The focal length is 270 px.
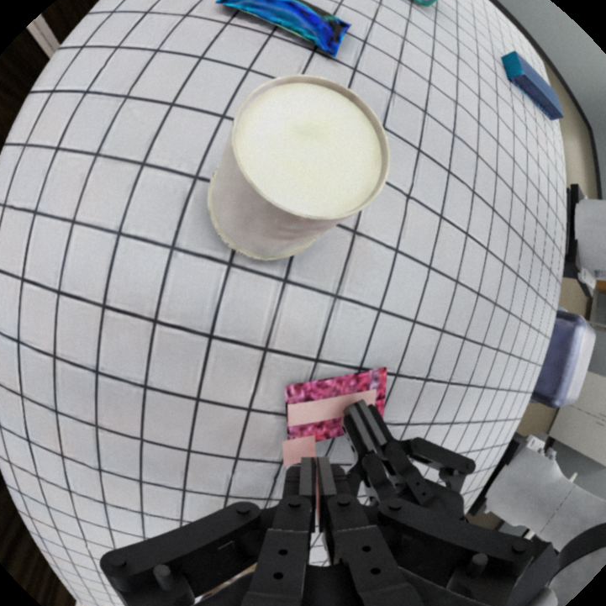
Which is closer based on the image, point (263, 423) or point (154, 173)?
point (154, 173)

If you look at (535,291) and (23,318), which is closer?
(23,318)

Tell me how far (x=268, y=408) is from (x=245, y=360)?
4.2 centimetres

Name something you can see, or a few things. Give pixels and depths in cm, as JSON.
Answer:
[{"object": "blue packet", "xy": [321, 33], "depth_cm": 14.0}, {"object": "blue box", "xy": [508, 78], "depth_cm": 22.1}, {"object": "pink paper strip", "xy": [317, 413], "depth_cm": 19.2}, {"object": "pink patterned card", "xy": [371, 382], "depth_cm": 20.5}]

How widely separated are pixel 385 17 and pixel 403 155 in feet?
0.601

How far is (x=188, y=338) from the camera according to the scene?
16.2cm

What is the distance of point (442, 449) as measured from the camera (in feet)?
0.521

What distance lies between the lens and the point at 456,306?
0.225m

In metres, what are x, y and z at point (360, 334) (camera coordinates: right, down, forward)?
(0.043, 0.024, 0.199)

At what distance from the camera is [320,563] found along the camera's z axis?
0.243m

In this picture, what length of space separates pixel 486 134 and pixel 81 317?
0.413 meters

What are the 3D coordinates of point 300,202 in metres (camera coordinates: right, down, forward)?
(-0.001, -0.031, 0.080)

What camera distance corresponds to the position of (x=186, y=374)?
16.5 cm

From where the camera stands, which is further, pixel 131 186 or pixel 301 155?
pixel 131 186

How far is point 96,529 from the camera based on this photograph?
0.151 m

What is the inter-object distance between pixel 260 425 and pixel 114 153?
217mm

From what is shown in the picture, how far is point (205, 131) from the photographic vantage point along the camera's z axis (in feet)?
0.476

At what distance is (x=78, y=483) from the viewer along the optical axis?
14.4 centimetres
